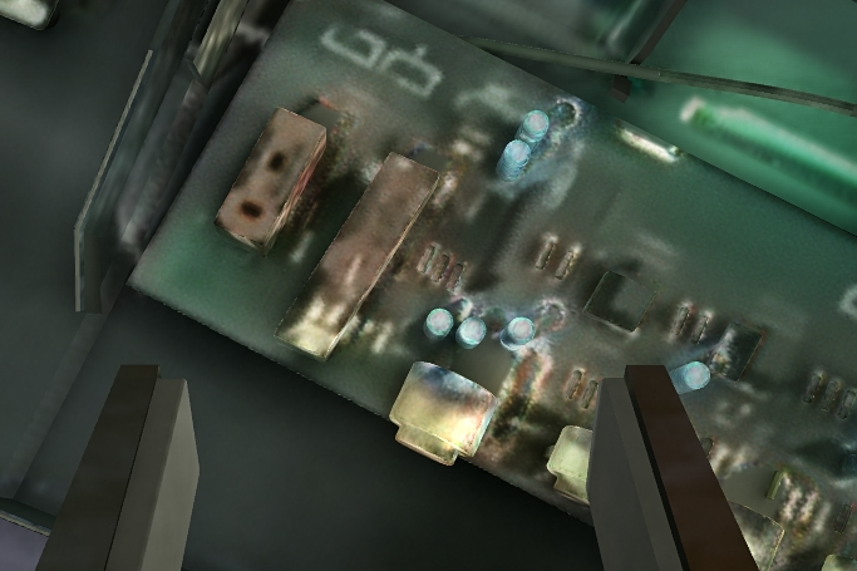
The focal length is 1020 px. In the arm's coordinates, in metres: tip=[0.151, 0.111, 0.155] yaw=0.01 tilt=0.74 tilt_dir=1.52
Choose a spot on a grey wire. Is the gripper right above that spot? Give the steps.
Grey wire: pixel (584, 60)
Going straight down, the gripper lands at: (356, 429)
Error right in the picture ~ 0.048 m
Error up in the picture ~ 0.077 m
Picture right, in the arm's axes = (cos(yaw), sin(yaw)) = (cos(0.01), sin(0.01)) = (1.000, 0.010)
Picture up, in the arm's axes = (-sin(yaw), cos(yaw)) = (-0.010, 1.000)
Move = error right * picture right + error up * picture up = 0.048 * (1.000, 0.010) + 0.077 * (-0.010, 1.000) = (0.047, 0.077) m
Target = tip + move = (0.151, 0.111) + (0.047, 0.077) = (0.198, 0.188) m
Distance to move = sqrt(0.047**2 + 0.077**2) = 0.090 m
Lined up (within 0.02 m)? 0.090 >= 0.02, so no
